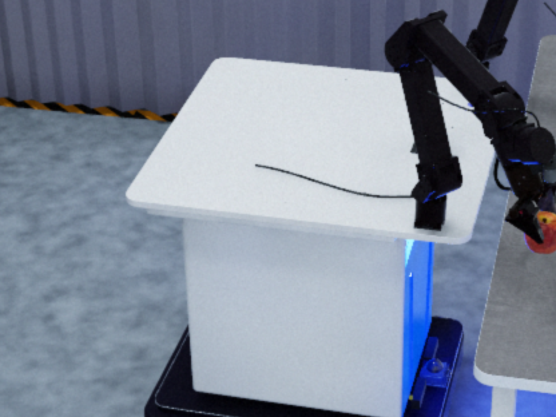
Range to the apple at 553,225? 2.76 metres or so.
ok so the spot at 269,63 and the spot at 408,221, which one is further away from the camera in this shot The spot at 269,63, I'd say.
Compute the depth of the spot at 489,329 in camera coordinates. That's 2.71 metres.
